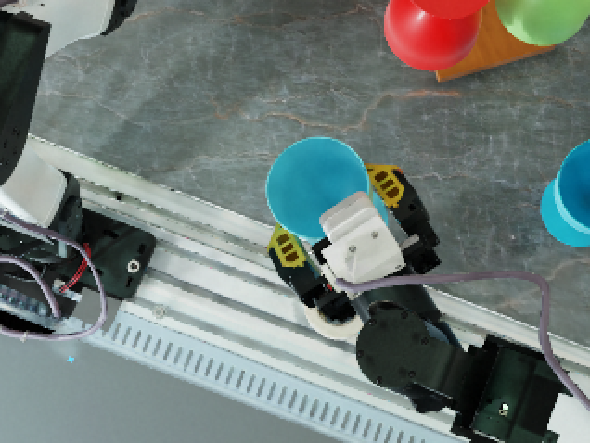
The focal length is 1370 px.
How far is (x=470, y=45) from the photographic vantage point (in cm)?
115.6

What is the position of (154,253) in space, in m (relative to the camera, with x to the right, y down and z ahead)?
(-0.140, 0.031, 1.364)

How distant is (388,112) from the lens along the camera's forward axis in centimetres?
136.2

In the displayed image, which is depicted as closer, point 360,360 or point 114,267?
point 360,360

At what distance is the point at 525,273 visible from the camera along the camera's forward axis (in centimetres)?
99.5

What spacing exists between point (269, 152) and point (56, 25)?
35.4 centimetres

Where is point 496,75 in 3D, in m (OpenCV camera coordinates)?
(0.201, -0.146, 1.359)

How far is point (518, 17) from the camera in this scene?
114.7 centimetres

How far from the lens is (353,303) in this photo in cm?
109.0

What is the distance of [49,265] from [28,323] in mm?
90

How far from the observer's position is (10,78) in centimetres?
96.9

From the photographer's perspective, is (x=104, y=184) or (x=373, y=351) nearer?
(x=373, y=351)

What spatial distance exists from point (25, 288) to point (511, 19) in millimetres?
552

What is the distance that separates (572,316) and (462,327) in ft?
0.35

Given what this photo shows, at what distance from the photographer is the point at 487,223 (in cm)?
134.3

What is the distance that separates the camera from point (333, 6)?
4.523ft

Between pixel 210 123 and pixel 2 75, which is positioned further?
pixel 210 123
